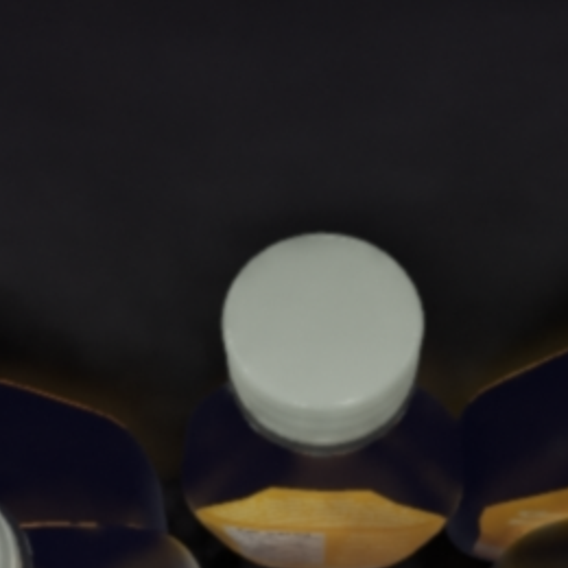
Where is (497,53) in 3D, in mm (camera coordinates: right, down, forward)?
(32, -34, 115)

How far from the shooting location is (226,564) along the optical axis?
0.910 ft

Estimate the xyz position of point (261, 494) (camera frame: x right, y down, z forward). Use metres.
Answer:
(-0.005, 0.051, 0.181)

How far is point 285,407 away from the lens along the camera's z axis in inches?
5.17

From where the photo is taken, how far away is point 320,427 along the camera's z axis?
0.445ft

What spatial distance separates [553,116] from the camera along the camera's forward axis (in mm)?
127

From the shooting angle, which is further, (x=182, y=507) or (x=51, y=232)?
(x=182, y=507)

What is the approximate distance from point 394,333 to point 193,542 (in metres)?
0.18

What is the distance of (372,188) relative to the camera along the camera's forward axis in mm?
143

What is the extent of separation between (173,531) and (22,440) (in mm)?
120

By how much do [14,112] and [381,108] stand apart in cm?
5.7

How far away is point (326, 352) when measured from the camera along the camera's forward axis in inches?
5.29

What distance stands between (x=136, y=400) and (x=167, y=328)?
1.82 inches

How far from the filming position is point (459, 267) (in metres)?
0.17

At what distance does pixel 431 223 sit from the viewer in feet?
0.50
